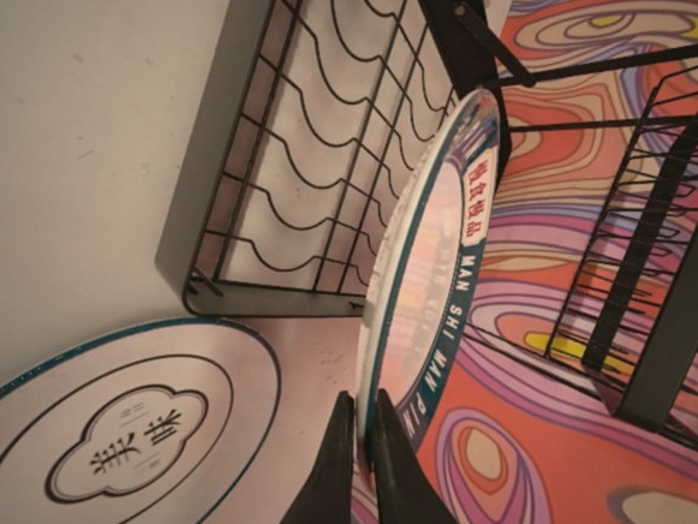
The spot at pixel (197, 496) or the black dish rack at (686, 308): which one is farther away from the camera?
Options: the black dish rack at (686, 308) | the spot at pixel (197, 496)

the spot at pixel (197, 496)

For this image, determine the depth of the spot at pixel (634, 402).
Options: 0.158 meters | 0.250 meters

0.158 meters

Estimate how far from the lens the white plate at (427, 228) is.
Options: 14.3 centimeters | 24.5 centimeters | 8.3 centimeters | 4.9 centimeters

14.3 centimeters

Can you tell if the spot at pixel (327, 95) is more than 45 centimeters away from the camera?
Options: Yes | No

No

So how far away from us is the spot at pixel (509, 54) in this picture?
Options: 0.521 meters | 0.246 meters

0.246 meters

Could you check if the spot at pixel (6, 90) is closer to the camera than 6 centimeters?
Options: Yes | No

No

